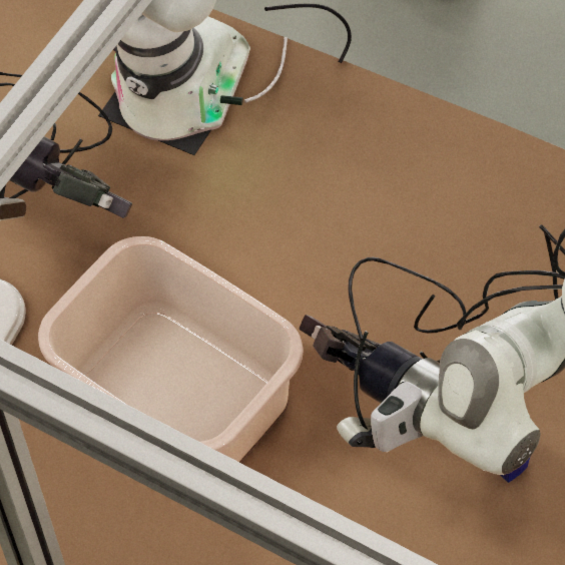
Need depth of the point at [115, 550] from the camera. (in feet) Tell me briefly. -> It's 10.7 ft away.
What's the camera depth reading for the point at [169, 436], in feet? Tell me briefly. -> It's roughly 6.3 ft from the lens.
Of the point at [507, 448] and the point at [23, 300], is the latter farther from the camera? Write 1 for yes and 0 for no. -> 1
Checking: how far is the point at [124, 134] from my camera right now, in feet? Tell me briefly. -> Roughly 11.9 ft from the viewpoint.
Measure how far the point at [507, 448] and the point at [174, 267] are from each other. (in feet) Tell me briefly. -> Straight line: 2.0 ft.
